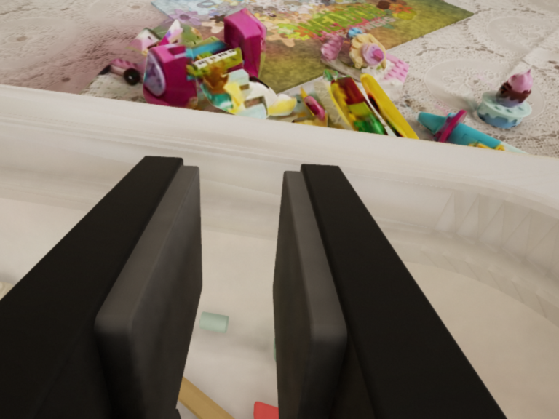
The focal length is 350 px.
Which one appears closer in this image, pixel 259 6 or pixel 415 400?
pixel 415 400

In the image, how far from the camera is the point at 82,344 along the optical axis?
0.082ft

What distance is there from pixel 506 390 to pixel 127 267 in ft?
0.45

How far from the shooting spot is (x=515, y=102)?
266mm

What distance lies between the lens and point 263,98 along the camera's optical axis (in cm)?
20.3

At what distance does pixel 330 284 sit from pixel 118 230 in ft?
0.08

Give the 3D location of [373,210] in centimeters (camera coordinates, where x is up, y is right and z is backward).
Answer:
(0.0, 2.7, -10.2)

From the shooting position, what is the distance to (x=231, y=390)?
0.13m

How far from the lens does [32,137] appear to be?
9.6 centimetres

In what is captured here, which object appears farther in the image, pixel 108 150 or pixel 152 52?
pixel 152 52

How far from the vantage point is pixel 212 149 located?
0.09 metres

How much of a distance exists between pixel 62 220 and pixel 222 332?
0.248ft

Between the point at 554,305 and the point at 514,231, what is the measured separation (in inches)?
0.84

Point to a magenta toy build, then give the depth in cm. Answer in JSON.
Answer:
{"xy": [175, 86], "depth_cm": 20.4}

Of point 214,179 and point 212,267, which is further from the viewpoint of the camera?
point 212,267

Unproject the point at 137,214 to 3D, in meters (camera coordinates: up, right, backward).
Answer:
(-0.001, -0.017, -0.040)

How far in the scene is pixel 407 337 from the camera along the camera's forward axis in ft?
0.09

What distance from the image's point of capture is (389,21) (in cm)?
38.9
